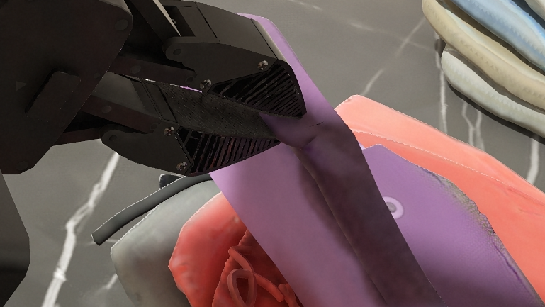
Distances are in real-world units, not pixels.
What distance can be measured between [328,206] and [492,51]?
15.17 inches

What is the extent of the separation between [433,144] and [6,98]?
402 millimetres

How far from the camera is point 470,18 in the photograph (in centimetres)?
80.3

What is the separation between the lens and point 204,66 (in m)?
0.365

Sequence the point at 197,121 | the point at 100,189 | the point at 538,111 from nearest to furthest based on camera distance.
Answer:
the point at 197,121, the point at 100,189, the point at 538,111

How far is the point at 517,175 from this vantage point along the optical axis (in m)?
0.658

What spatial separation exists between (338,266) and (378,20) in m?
0.498

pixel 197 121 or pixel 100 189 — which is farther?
pixel 100 189

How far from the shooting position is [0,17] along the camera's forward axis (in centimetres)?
28.8

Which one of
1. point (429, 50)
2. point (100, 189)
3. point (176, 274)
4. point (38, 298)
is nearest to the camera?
point (176, 274)

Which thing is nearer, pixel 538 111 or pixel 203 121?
pixel 203 121

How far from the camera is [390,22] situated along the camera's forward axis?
2.976 feet

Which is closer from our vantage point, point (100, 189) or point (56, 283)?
point (56, 283)

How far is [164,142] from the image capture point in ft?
1.267

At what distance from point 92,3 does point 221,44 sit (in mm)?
71

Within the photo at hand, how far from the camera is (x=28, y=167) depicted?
1.120ft

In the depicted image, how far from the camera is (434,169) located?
640 millimetres

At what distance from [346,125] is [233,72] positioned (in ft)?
0.232

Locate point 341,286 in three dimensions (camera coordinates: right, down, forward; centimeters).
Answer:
(3.2, 6.2, 45.0)

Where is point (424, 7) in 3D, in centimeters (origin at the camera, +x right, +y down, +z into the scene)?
(13.1, -12.6, 82.9)

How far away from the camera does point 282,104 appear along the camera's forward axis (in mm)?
407

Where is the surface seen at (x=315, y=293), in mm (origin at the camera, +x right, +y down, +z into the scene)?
(22, 71, 487)

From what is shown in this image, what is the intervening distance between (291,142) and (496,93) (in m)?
0.421
